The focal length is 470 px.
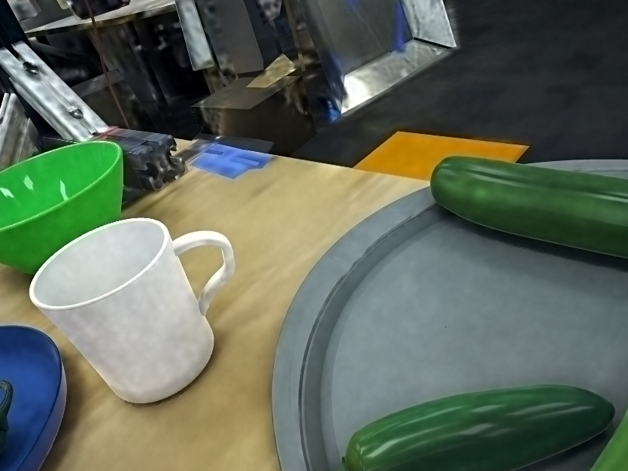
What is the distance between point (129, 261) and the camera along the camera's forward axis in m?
0.288

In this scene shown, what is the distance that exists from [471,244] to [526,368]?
0.101 metres

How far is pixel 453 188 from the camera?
305 mm

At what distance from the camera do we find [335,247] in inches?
12.79

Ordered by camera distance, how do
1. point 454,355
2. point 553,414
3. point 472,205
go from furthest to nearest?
point 472,205 > point 454,355 > point 553,414

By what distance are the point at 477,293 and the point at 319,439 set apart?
12.2cm

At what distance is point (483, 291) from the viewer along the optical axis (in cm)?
27.2

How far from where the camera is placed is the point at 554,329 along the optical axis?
0.785ft

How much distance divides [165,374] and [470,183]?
213 millimetres

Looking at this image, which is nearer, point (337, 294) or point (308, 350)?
point (308, 350)

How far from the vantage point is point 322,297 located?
28.9 centimetres

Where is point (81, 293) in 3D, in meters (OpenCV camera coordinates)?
(-0.134, 0.033, 0.274)

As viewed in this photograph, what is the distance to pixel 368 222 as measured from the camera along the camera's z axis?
1.112 feet

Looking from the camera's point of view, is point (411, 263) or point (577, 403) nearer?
point (577, 403)

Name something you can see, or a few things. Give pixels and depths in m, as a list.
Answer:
- large cucumber (589, 199): 0.252 m
- white cup (117, 304): 0.224 m

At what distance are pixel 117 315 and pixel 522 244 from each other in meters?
0.237

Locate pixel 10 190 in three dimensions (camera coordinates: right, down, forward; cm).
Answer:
(-29.3, -4.3, 46.1)

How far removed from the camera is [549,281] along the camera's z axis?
266mm
